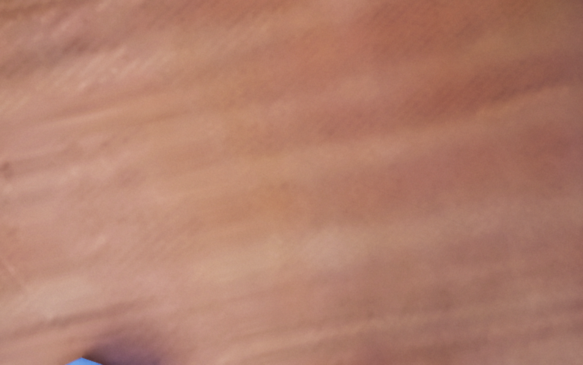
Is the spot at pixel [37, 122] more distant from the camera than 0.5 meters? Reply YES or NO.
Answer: NO
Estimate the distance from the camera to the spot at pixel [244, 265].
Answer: 0.233 meters
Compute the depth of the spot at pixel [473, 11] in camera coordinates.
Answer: 0.243 meters
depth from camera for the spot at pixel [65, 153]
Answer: 0.236 meters
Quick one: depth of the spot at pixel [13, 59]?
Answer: 0.240 meters
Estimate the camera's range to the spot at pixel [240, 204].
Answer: 0.235 meters
